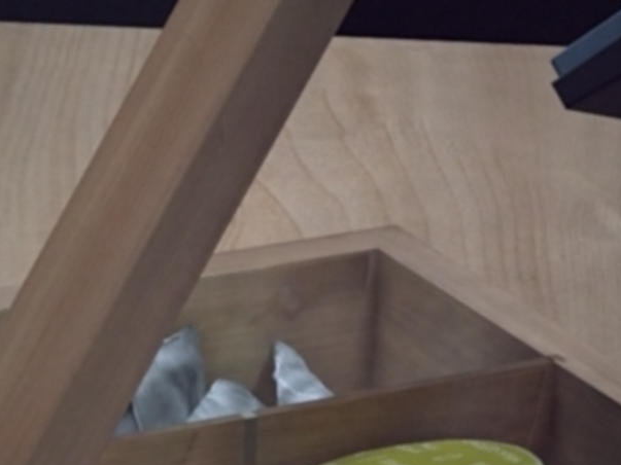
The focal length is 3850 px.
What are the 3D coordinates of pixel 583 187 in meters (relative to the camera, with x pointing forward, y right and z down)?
(1.093, 0.077, -0.013)

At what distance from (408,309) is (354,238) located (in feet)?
0.074

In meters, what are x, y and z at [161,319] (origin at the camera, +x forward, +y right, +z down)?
(0.533, -0.021, 0.012)

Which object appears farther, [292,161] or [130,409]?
[292,161]

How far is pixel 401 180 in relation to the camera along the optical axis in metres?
1.093

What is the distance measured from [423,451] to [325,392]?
6.4 cm

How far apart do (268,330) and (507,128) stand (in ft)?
1.111

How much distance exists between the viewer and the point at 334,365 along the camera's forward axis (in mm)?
824

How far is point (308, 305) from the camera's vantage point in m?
0.816

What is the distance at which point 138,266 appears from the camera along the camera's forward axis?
52.9 centimetres

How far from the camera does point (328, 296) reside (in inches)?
32.18

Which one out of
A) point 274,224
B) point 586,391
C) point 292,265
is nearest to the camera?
point 586,391

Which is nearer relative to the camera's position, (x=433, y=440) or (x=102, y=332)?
(x=102, y=332)

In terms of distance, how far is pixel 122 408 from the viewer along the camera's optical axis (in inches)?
21.07

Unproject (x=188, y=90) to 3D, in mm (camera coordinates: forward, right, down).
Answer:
(534, -17, -20)

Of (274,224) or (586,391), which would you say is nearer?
(586,391)

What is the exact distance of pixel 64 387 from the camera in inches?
20.85

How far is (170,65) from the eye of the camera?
541 millimetres

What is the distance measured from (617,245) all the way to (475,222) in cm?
4.1

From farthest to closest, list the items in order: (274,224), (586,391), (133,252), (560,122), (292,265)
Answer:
1. (560,122)
2. (274,224)
3. (292,265)
4. (586,391)
5. (133,252)

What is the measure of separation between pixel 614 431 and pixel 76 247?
0.229 m

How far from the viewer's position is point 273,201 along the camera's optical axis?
3.521ft

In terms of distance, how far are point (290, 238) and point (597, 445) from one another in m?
0.302
